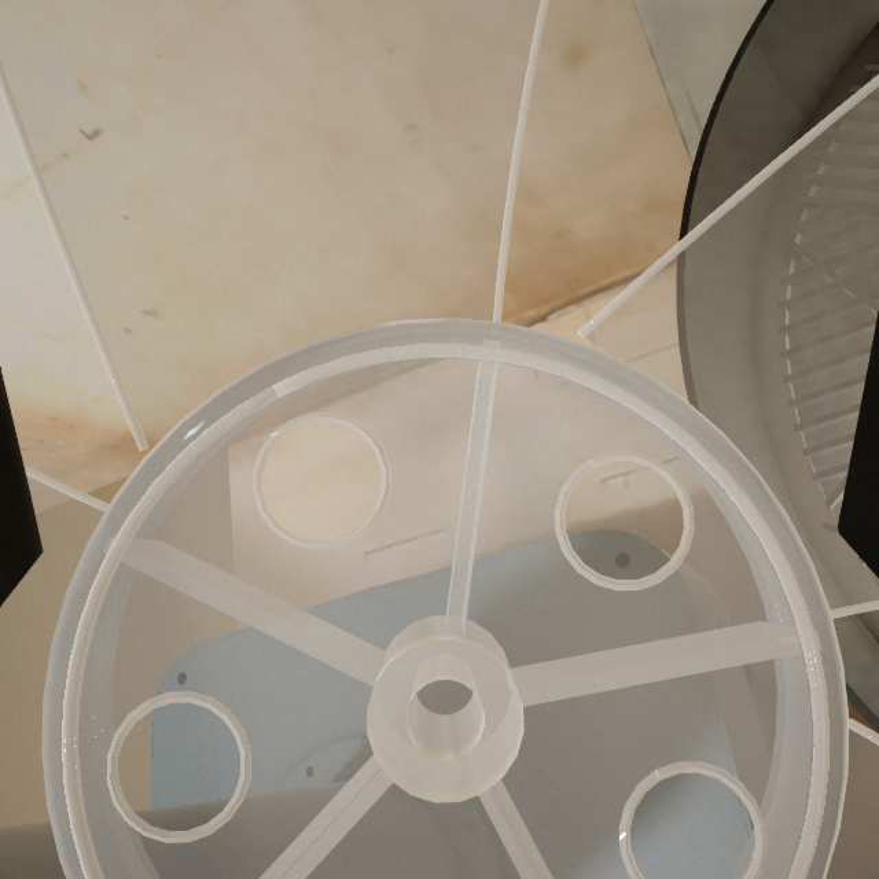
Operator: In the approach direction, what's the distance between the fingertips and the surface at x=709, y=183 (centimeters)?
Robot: Still 20.5 centimeters.
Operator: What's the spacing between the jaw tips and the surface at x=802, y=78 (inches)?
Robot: 10.8 inches, roughly.
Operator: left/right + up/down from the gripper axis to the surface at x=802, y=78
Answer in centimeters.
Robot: It's 13.1 centimeters right and 3.1 centimeters up.
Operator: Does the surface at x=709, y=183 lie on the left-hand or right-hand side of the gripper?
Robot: Right!
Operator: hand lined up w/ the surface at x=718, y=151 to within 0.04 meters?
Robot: No
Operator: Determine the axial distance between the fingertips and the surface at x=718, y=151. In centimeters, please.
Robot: 21.2 centimeters along the approach axis.
